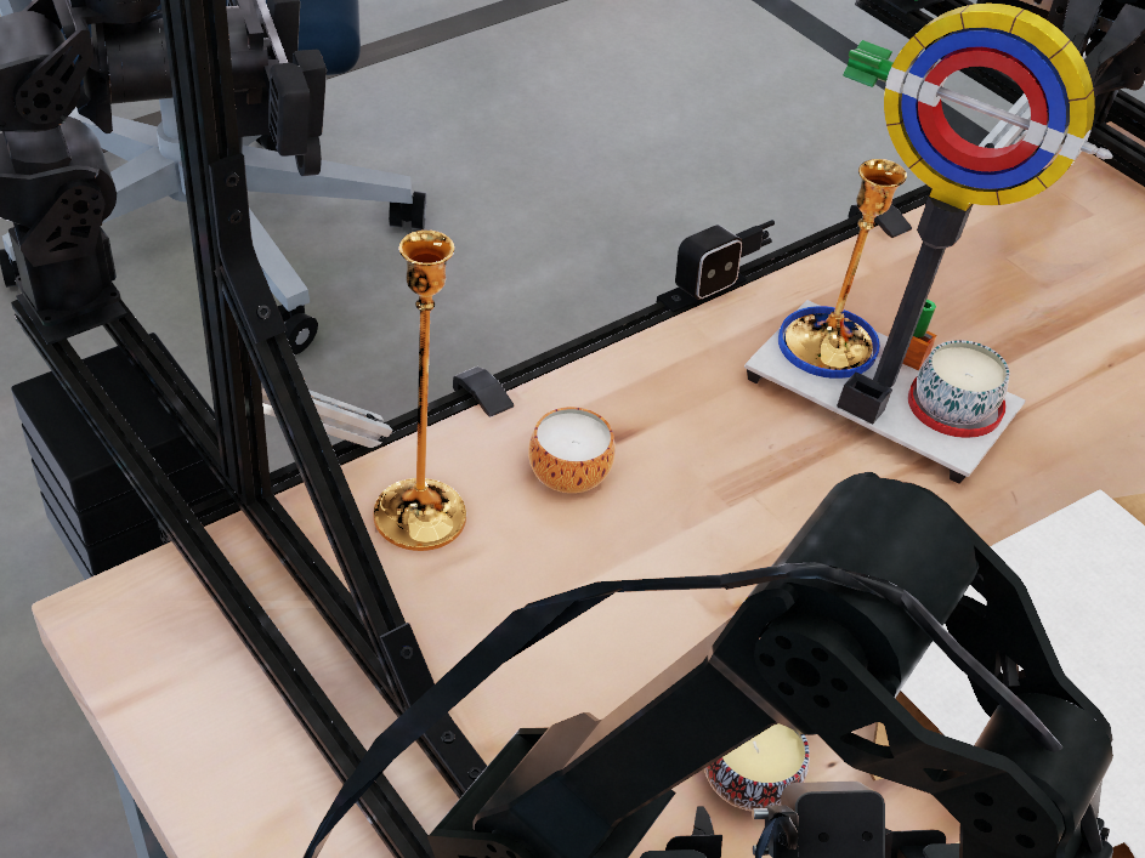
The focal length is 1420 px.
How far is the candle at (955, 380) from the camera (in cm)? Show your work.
True size ≈ 6.2 cm
Endpoints: (919, 371), (1006, 393)
Size in the image = sqrt((1006 - 919)^2 + (393 - 371)^2) = 90 px
Distance from the camera = focal length * true size / size in the image = 1420 * 6.2 / 90 = 97.8 cm
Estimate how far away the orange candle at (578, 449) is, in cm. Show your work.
True size ≈ 6.2 cm
Endpoints: (528, 449), (615, 449)
Size in the image = 615 - 528 = 87 px
Distance from the camera = focal length * true size / size in the image = 1420 * 6.2 / 87 = 101.2 cm
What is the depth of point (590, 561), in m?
0.996
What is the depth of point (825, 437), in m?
1.071
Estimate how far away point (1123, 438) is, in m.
1.068
